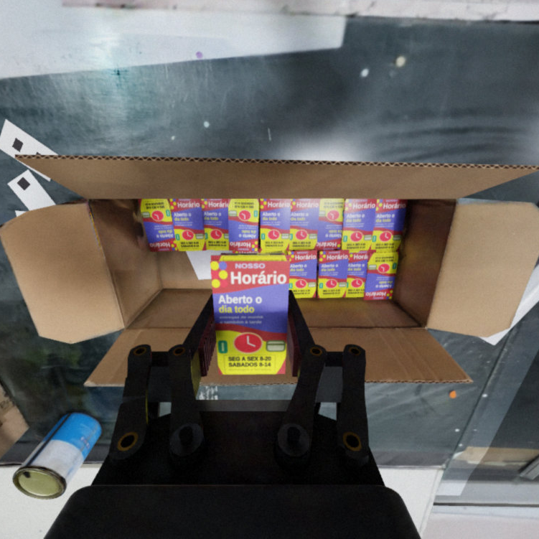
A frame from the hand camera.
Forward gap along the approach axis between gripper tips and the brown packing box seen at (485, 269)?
Counting only the direction the gripper points, the brown packing box seen at (485, 269) is ahead of the jaw tips by 0.095m.

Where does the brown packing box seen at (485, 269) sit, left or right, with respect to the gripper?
To grasp the brown packing box seen at (485, 269), the jaws have to slide right.

